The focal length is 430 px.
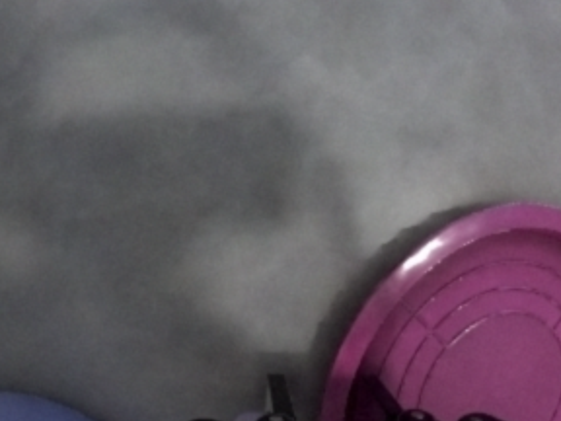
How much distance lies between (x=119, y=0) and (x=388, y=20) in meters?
0.116

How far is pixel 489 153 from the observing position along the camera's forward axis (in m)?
0.172

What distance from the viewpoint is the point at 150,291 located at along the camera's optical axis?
16.2 centimetres

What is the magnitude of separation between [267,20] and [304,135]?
0.052 meters

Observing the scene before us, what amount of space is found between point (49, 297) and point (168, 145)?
0.082m

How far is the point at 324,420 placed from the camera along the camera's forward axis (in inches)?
5.79

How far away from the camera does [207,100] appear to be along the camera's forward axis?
0.166m

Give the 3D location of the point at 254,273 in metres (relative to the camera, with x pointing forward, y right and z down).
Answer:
(0.165, -0.010, 0.025)

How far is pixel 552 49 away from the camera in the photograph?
176 millimetres

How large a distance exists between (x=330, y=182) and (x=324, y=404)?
8.5 cm

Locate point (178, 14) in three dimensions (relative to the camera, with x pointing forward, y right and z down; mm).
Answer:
(166, -42, -84)

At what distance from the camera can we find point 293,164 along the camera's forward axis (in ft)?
0.548

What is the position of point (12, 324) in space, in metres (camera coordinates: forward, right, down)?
(0.158, -0.118, 0.048)

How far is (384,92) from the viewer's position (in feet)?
0.558

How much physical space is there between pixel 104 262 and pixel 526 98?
0.201 m

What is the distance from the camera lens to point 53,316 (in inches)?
6.29

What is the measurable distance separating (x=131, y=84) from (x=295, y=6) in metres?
0.076

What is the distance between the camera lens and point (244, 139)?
0.545 ft
